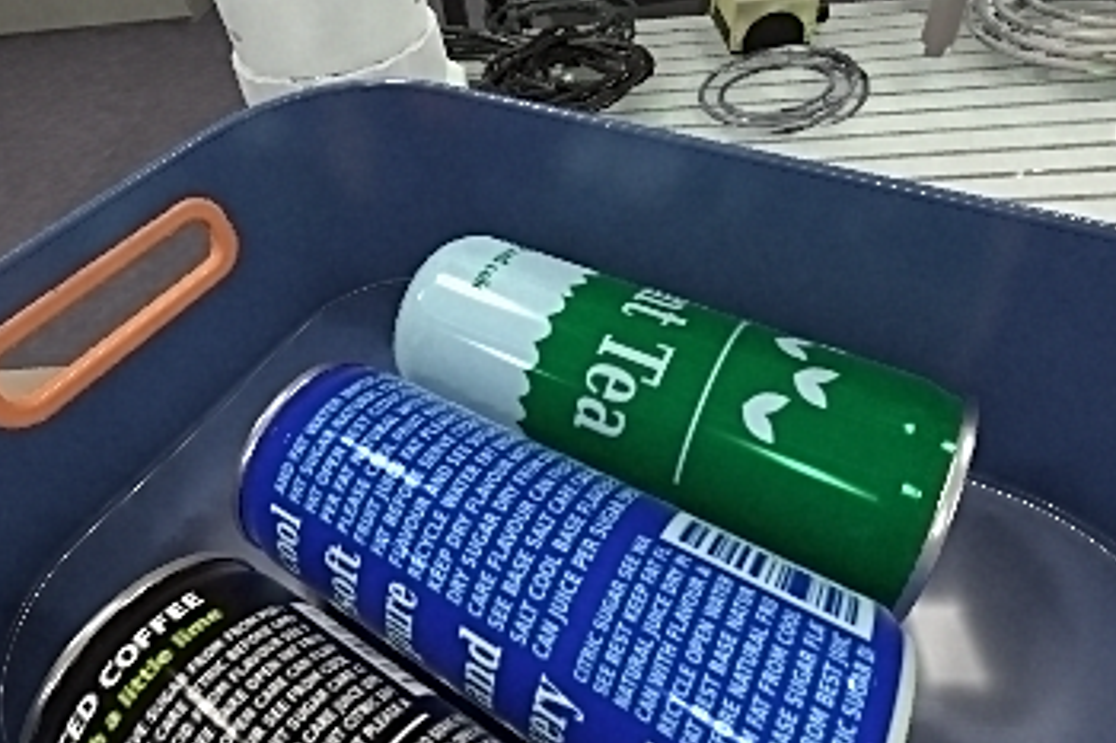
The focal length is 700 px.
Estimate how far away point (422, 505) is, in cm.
13.8
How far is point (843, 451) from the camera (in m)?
0.138
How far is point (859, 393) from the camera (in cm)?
14.4
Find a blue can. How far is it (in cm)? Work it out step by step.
Location: (521, 604)
Opposite edges: (507, 726), (665, 500)
Size in the image = √((665 - 507)² + (726 - 500)²) = 276 px
Physical size ≈ 5.0 cm
Distance = focal length · physical size / size in the image = 700 · 5.0 / 276 = 12.7 cm
